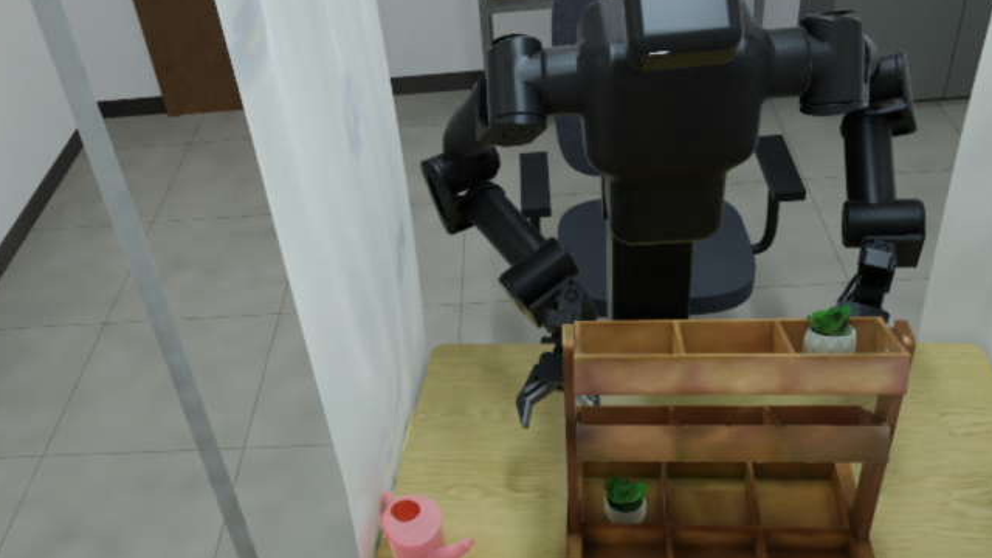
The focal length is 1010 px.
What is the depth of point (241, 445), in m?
2.867
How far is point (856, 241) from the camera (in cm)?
163.5
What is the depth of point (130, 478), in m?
2.818
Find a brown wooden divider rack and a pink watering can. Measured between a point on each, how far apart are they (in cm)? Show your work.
Brown wooden divider rack: at (794, 495), depth: about 158.4 cm
Pink watering can: at (420, 555), depth: about 147.3 cm
Offset across the image: about 58.9 cm
Depth offset = 158.4 - 147.3 = 11.1 cm
Distance = sqrt(offset across the image^2 + depth offset^2) = sqrt(58.9^2 + 11.1^2) = 59.9 cm
